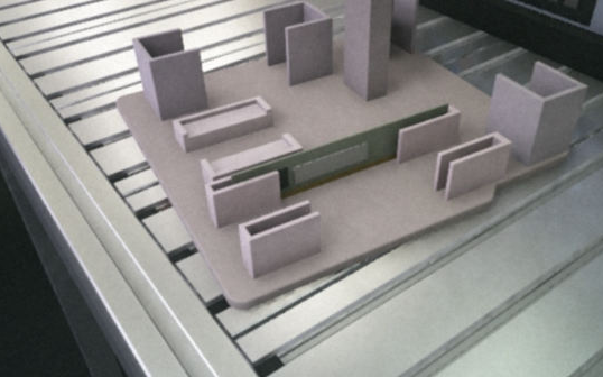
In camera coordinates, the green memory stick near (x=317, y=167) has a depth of 0.307 m.
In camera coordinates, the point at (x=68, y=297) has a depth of 0.785 m.
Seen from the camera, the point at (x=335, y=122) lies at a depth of 0.366 m.
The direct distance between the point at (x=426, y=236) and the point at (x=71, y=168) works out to 0.210 m.
